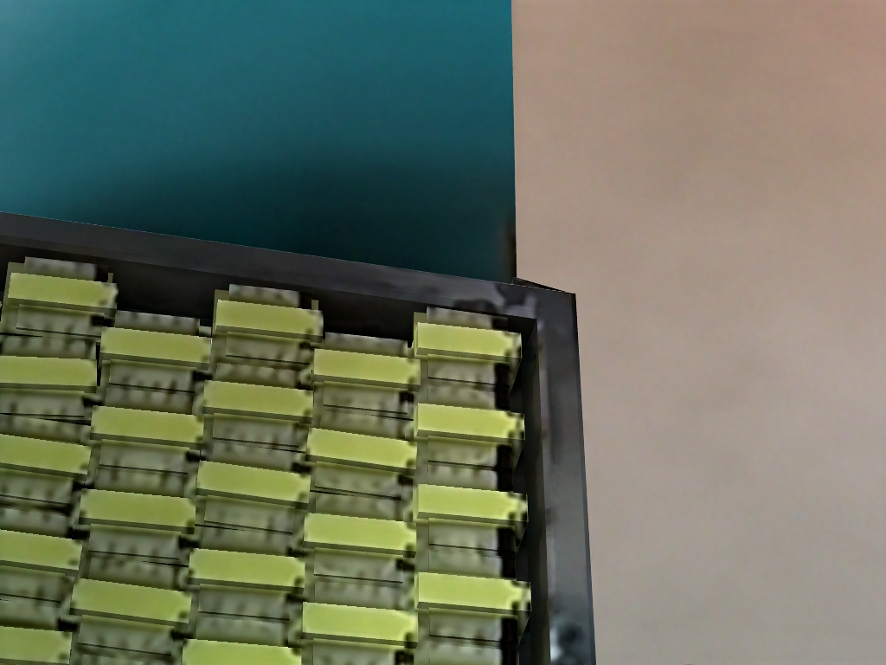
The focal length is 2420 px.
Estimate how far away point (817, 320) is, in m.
1.468
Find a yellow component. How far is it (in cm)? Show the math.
Location: (138, 422)
Endpoints: (90, 427), (203, 438)
Size in the image = sqrt((203 - 90)^2 + (438 - 427)^2) = 114 px
Real size ≈ 1.8 cm
Distance from the camera = focal length * real size / size in the image = 2420 * 1.8 / 114 = 38.2 cm
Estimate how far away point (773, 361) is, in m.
1.441
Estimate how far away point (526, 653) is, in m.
0.382
